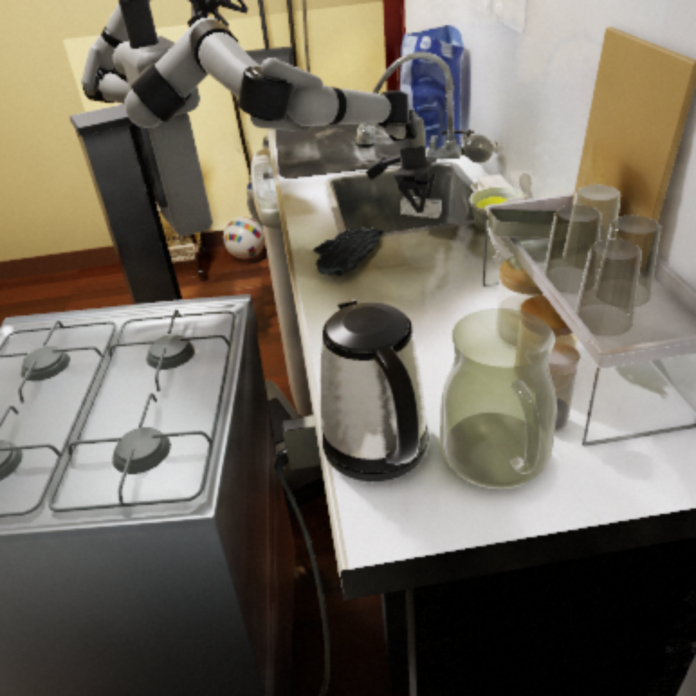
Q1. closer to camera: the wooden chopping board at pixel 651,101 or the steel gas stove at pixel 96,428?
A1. wooden chopping board

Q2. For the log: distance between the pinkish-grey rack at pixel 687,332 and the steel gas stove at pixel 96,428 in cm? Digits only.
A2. 90.3

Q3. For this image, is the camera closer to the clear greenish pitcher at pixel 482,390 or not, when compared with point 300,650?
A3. yes

